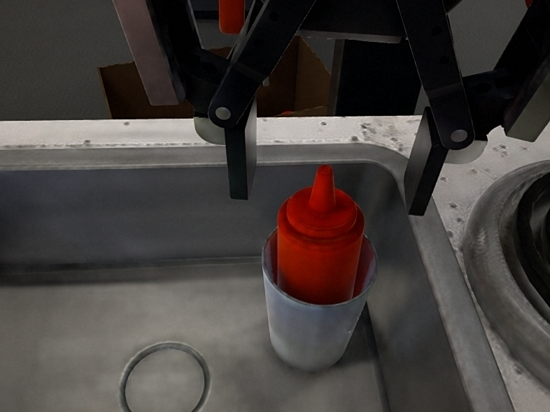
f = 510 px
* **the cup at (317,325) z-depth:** 20.7 cm.
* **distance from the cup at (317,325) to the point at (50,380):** 13.1 cm.
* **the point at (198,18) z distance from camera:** 146.7 cm.
